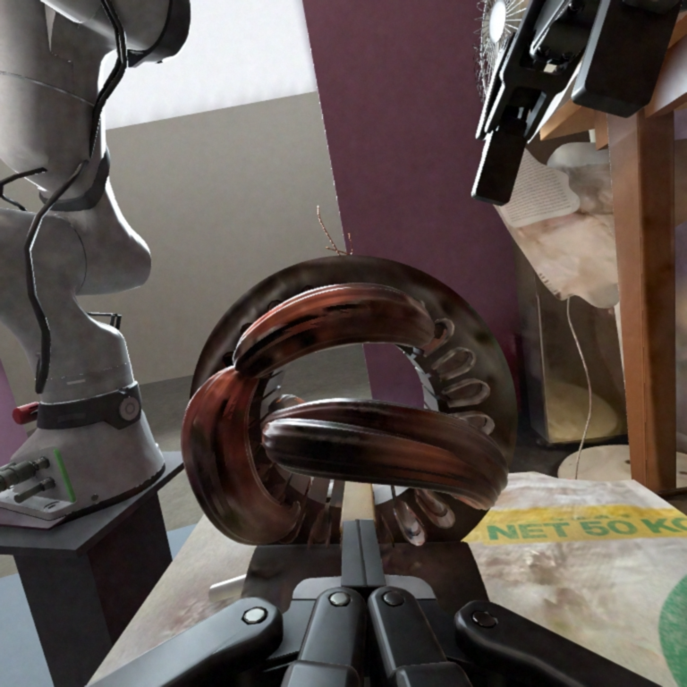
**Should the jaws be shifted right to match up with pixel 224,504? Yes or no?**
no

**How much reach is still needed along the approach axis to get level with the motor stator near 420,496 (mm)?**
34 millimeters.

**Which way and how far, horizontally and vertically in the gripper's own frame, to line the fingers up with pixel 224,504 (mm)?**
Move the gripper 51 millimeters left and 14 millimeters up.

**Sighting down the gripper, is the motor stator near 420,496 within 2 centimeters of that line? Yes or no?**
no

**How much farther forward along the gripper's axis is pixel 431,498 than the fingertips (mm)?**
46 millimeters or so.

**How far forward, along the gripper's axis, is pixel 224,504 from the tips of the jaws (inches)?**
0.3 inches along the approach axis.

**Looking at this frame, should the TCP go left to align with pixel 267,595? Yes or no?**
yes

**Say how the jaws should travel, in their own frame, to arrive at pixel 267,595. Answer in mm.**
Using the gripper's own axes, the move from the fingertips to pixel 267,595 is 36 millimeters left, 25 millimeters down and 16 millimeters forward.

